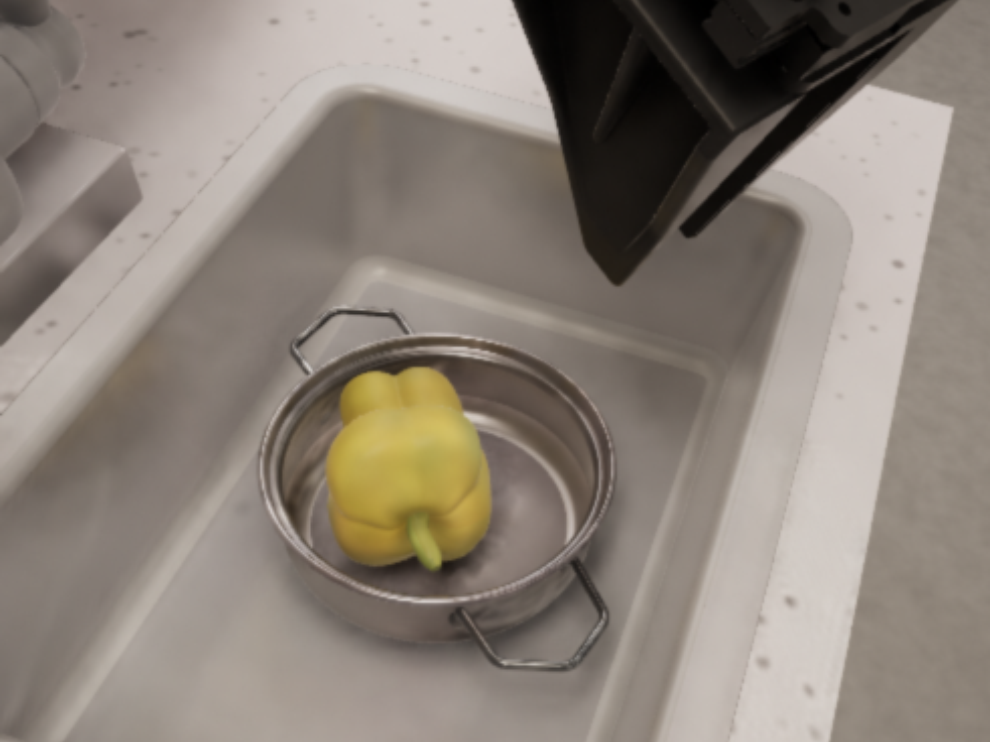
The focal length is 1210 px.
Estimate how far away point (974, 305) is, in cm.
132.6
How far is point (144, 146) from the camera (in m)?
0.362
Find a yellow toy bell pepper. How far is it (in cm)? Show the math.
Position in the image: (390, 480)
Endpoints: (326, 475), (487, 465)
Size in pixels = √((487 − 326)² + (475 − 465)²) = 161 px
Physical size ≈ 4.6 cm
Depth = focal length × physical size / size in pixels = 1210 × 4.6 / 161 = 34.6 cm
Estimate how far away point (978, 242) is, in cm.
140.1
